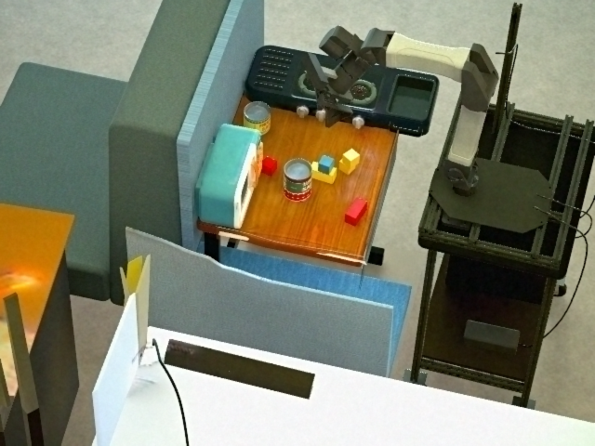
the long red block at <357, 203> camera depth: 14 feet.
the yellow block at <328, 179> z-depth: 14 feet.
the tomato sauce can at <301, 168> camera range: 14 feet.
3D distance between the spot at pixel <45, 386> and the yellow block at <328, 179>: 3 feet.
